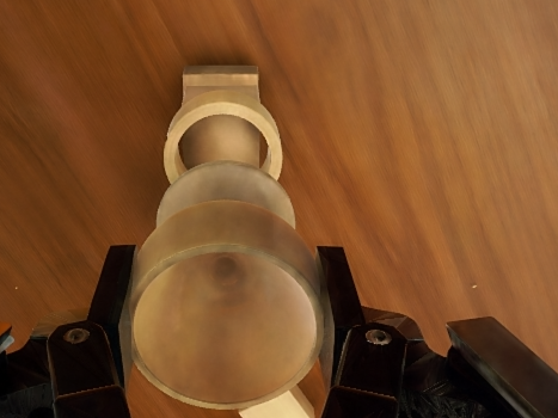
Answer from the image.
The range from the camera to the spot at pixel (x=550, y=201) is 32.0 cm.
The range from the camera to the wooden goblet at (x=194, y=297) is 18.3 cm.
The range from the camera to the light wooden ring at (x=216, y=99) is 23.1 cm.
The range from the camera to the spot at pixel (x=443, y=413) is 13.3 cm.
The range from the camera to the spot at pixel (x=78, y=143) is 29.3 cm.
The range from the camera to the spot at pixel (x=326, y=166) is 30.6 cm.
